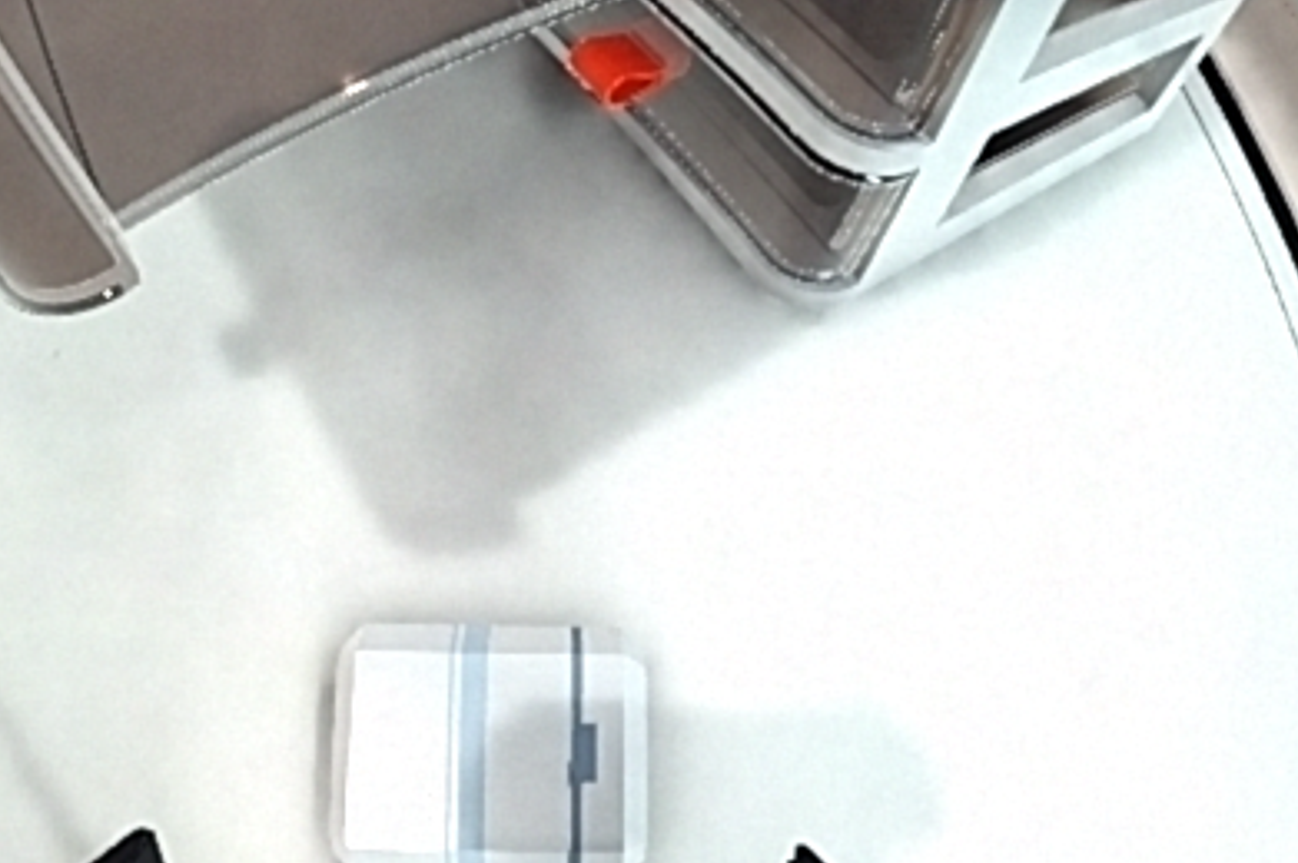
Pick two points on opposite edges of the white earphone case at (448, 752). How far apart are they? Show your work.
Real size ≈ 5.3 cm
Edges: (332, 750), (647, 758)
Size in the image = sqrt((647 - 332)^2 + (758 - 750)^2) = 315 px
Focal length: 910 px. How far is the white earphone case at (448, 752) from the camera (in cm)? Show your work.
Depth = focal length * real size / size in the image = 910 * 5.3 / 315 = 15.3 cm
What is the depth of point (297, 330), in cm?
19.9
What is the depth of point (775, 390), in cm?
19.3
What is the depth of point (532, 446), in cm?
18.9
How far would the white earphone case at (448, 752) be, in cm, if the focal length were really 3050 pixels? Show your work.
Depth = focal length * real size / size in the image = 3050 * 5.3 / 315 = 51.3 cm
